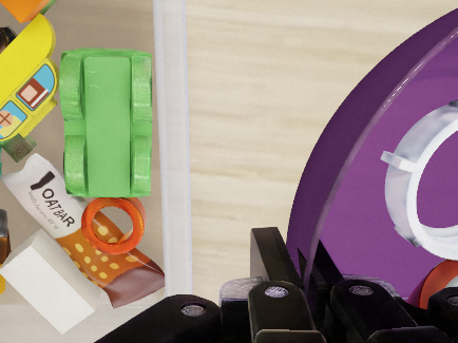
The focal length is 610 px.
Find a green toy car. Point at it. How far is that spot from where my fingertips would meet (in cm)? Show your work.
Where the fingertips would meet: at (280, 260), depth: about 17.3 cm
Green toy car: at (94, 100), depth: about 37.2 cm
Ahead = object depth - fingertip depth = 37.2 - 17.3 = 19.9 cm
Right of the fingertips: about -8.0 cm
Down from the fingertips: about -8.1 cm
Distance = sqrt(ahead^2 + right^2 + down^2) = sqrt(19.9^2 + (-8.0)^2 + (-8.1)^2) = 22.9 cm
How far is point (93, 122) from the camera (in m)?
0.378
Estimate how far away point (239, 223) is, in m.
0.429
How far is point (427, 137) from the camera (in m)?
0.199
